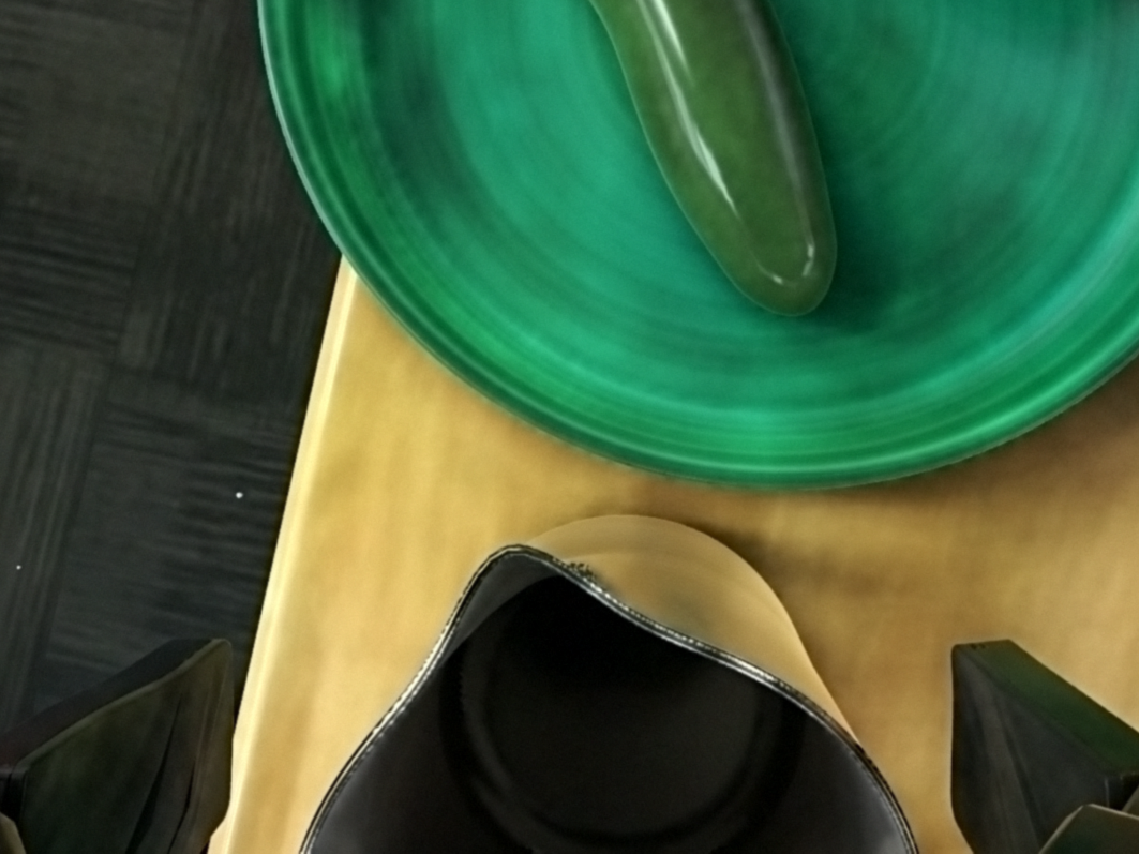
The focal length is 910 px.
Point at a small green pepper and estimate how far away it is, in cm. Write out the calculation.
Pixel: (701, 78)
Endpoints: (626, 82), (772, 6)
Apparent size = √((772 - 626)² + (82 - 6)²) = 165 px
Real size ≈ 2.8 cm
Distance from the camera = focal length × real size / apparent size = 910 × 2.8 / 165 = 15.4 cm
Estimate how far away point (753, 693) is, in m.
0.178
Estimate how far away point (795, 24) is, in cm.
18.2
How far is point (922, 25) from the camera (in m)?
0.182
